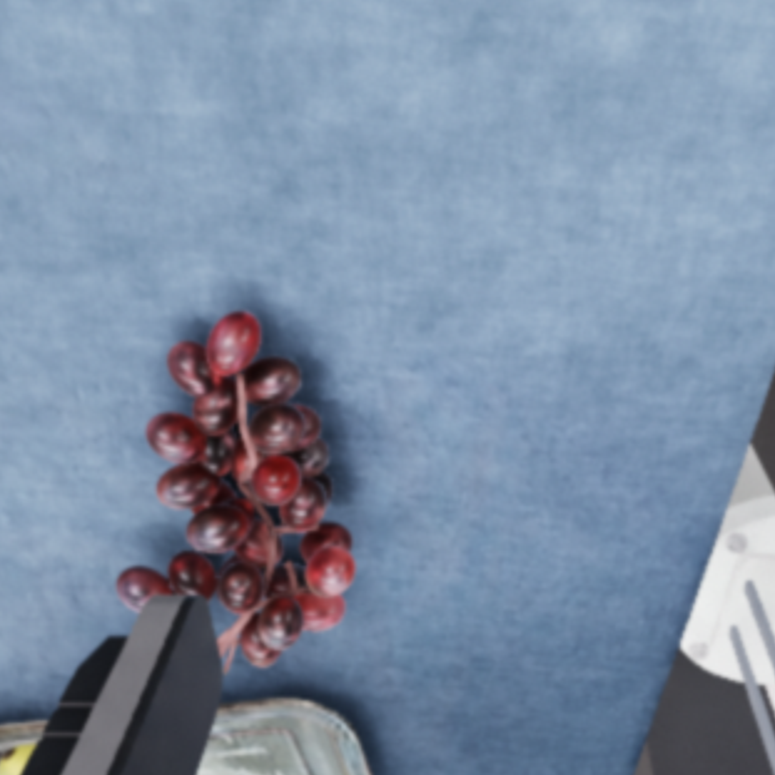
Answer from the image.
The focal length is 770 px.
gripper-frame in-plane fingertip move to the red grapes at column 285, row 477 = 3 in to the left, then 3 in down.
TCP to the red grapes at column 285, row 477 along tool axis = 5 in.
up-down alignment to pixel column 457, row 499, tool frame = 5 in down.
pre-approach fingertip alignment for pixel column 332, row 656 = 3 in to the left, then 9 in down.
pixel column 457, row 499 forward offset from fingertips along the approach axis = 7 in.
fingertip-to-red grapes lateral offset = 3 in to the left.
